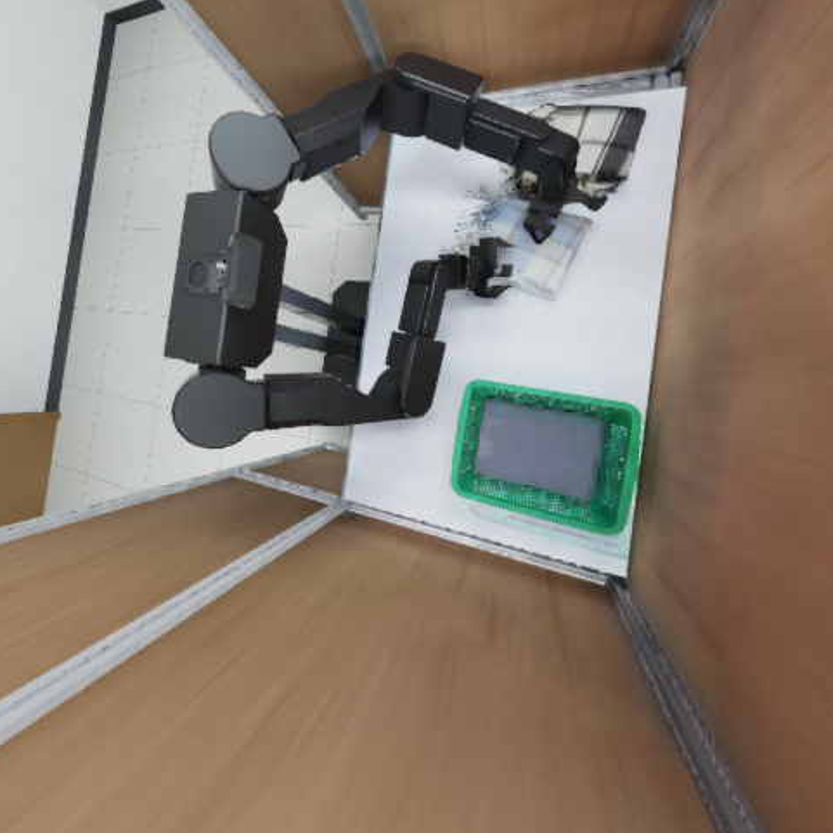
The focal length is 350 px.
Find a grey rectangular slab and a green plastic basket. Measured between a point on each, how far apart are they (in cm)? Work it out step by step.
Grey rectangular slab: at (549, 444), depth ≈ 78.2 cm
Green plastic basket: at (600, 510), depth ≈ 74.2 cm
Offset across the image ≈ 16.1 cm
Depth offset = 78.2 - 74.2 = 4.0 cm
Total distance = √(offset across the image² + depth offset²) = √(16.1² + 4.0²) = 16.6 cm
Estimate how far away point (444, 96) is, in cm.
62.8
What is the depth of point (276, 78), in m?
1.043
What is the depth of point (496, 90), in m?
0.976
